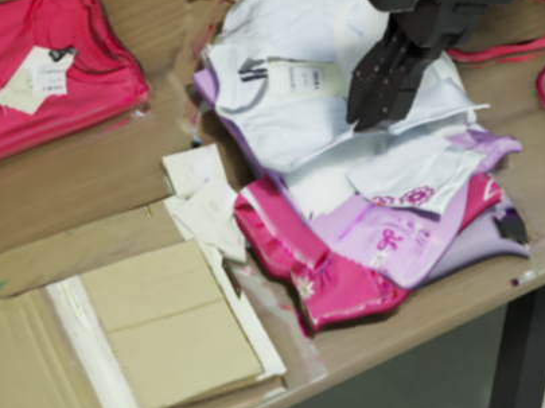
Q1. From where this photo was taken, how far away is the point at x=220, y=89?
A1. In this image, the depth of the point at x=220, y=89 is roughly 2.57 meters.

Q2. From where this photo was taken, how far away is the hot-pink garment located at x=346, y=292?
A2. In this image, the depth of the hot-pink garment located at x=346, y=292 is roughly 2.44 meters.

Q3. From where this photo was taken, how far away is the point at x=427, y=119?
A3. In this image, the depth of the point at x=427, y=119 is roughly 2.49 meters.

